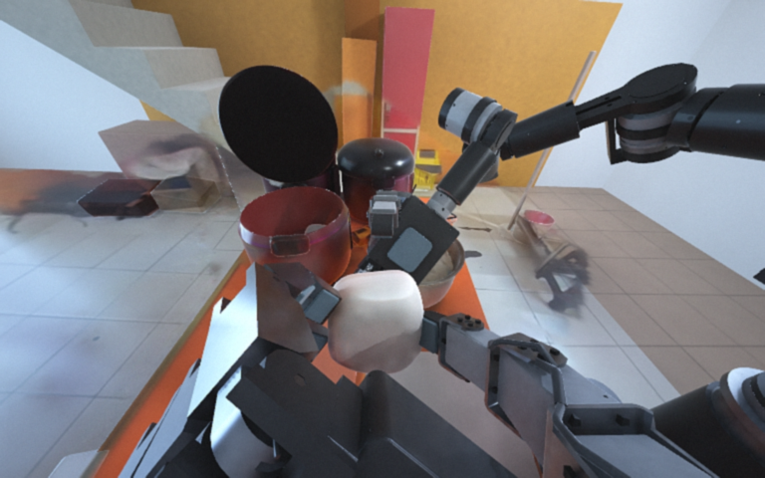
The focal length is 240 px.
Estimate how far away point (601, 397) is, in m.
0.092
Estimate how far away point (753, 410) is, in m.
0.355
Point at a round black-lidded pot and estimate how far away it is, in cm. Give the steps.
Location: (295, 125)
Opposite edges: (241, 160), (315, 86)
Size in pixels = sqrt((315 - 241)**2 + (160 - 86)**2) = 105 px
Real size ~ 26.0 cm
Depth = focal length * real size / size in pixels = 240 * 26.0 / 105 = 59.4 cm
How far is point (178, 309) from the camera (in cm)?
152.9
